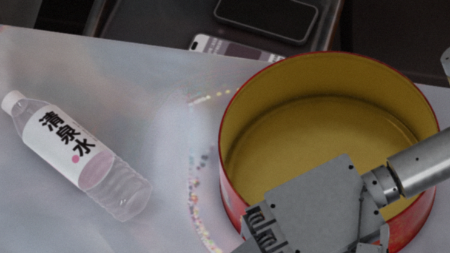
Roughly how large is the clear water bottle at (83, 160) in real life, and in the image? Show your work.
True size ≈ 21.3 cm
Edge pixels: (15, 103), (143, 209)
Apparent size = sqrt((143 - 15)^2 + (209 - 103)^2) = 166 px
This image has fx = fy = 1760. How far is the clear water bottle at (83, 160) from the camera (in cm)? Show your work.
Distance = focal length * true size / apparent size = 1760 * 21.3 / 166 = 225.8 cm
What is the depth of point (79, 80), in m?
2.282
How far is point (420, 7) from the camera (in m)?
3.344
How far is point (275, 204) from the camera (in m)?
1.882
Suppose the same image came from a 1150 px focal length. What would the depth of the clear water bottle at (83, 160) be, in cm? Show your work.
Distance = focal length * true size / apparent size = 1150 * 21.3 / 166 = 147.6 cm
